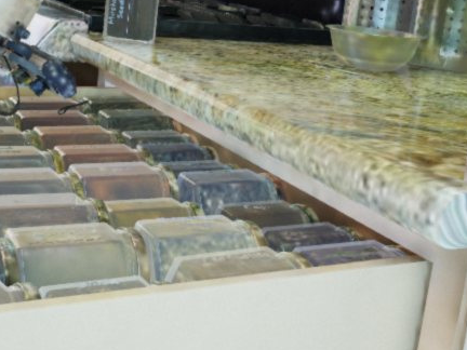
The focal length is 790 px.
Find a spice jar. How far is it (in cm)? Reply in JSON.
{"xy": [137, 22], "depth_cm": 107.7}
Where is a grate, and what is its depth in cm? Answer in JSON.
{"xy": [263, 29], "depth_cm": 129.3}
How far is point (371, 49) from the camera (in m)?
1.044
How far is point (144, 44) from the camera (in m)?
1.086
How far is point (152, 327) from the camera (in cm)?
47.7
